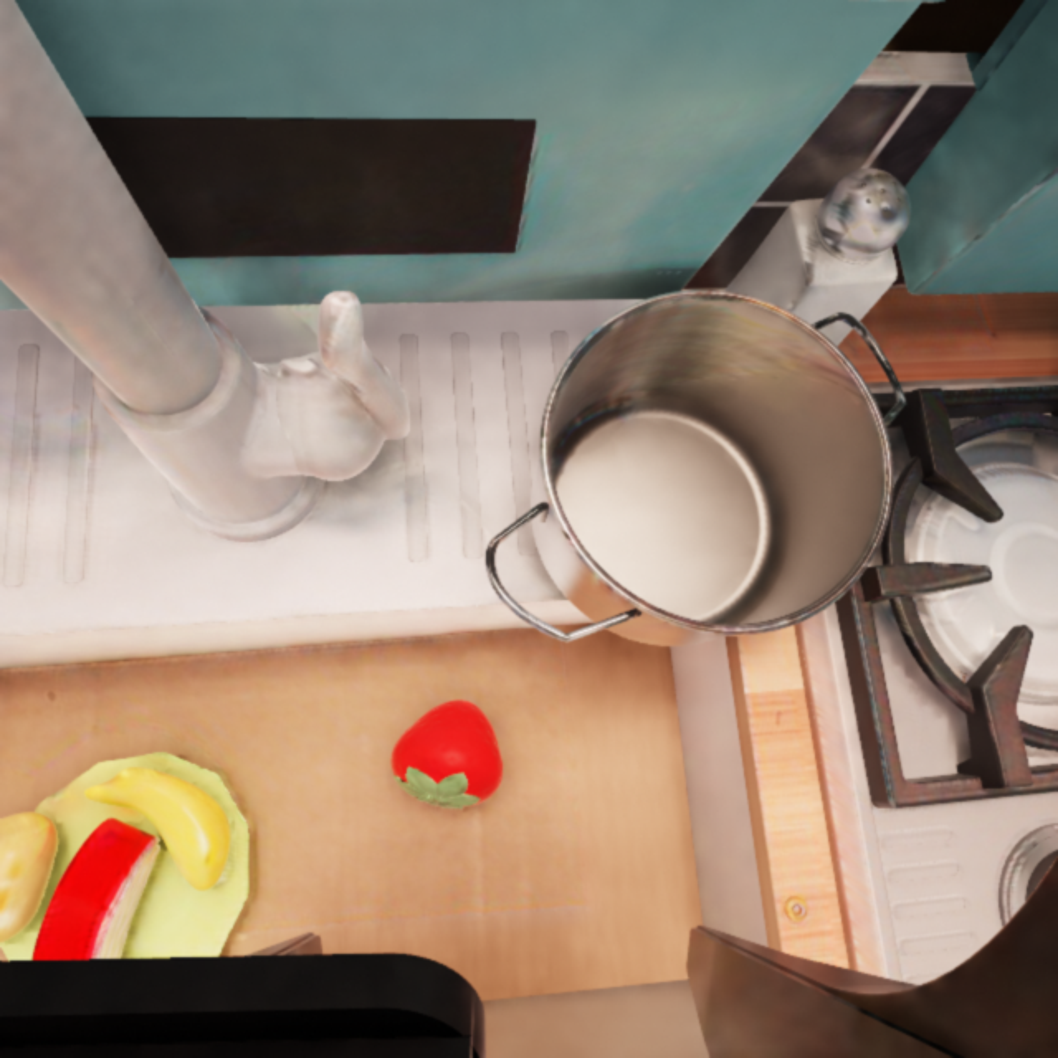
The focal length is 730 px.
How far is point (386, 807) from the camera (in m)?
0.306
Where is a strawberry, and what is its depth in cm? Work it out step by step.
Position in the image: (425, 754)
Edge pixels: (397, 785), (495, 736)
Size in the image = √((495 - 397)² + (785 - 736)²) = 110 px
Actual size ≈ 4.2 cm
Distance = focal length · actual size / size in the image = 730 · 4.2 / 110 = 27.9 cm
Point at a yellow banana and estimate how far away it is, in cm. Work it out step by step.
Position in the image: (152, 794)
Edge pixels: (119, 772), (226, 862)
Size in the image = √((226 - 119)² + (862 - 772)²) = 140 px
Actual size ≈ 5.5 cm
Distance = focal length · actual size / size in the image = 730 · 5.5 / 140 = 28.7 cm
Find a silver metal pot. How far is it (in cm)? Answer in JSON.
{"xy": [676, 428], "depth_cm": 25.9}
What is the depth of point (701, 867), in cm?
29.9
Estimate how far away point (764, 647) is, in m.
0.246
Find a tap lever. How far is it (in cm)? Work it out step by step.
Position in the image: (328, 419)
Edge pixels: (277, 416), (383, 364)
Size in the image = √((383 - 277)² + (416 - 364)²) = 118 px
Actual size ≈ 3.2 cm
Distance = focal length · actual size / size in the image = 730 · 3.2 / 118 = 19.8 cm
